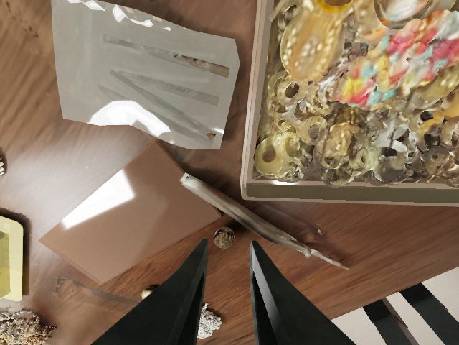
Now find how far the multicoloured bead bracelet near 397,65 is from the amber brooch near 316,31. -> 2.5 cm
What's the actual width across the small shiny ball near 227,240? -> 1.2 cm
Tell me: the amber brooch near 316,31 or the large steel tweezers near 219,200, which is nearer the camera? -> the amber brooch
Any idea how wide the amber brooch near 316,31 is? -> 2.1 cm
